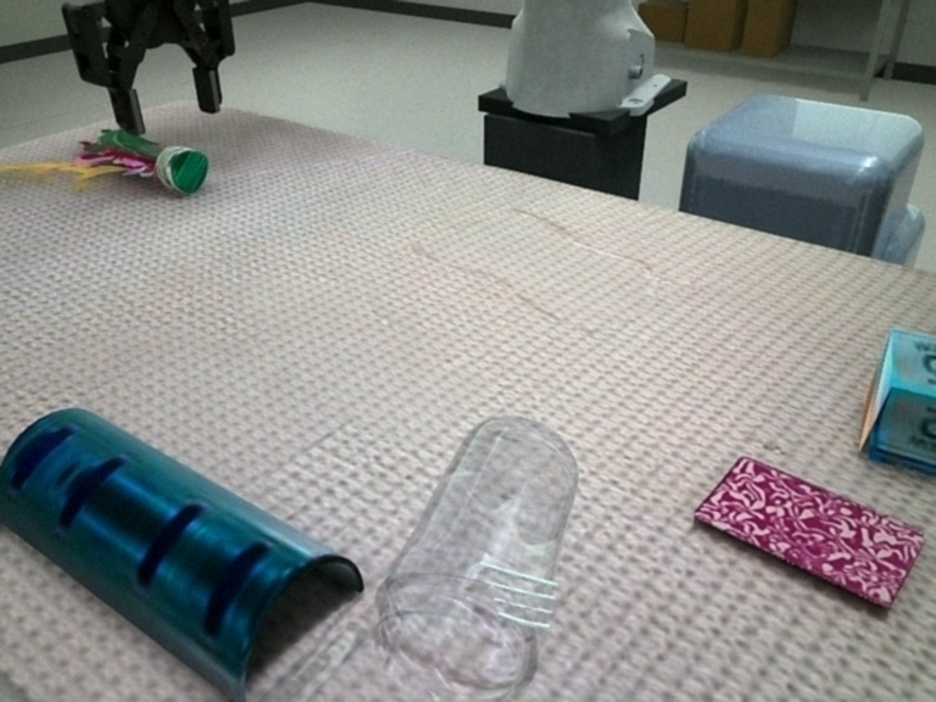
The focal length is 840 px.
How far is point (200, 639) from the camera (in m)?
0.312
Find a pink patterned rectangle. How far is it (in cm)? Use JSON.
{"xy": [804, 534], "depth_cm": 37.5}
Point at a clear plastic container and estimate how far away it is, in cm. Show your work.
Position in the image: (500, 506)
Opposite edges: (403, 545), (555, 575)
Span in the image = √((555 − 403)² + (575 − 545)²) = 155 px
Real span ≈ 5.9 cm
Distance = focal length × real span / span in the image = 840 × 5.9 / 155 = 32.0 cm
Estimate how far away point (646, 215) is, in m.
0.703
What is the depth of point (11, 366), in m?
0.506
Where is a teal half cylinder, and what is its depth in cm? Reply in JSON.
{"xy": [157, 557], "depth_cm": 32.8}
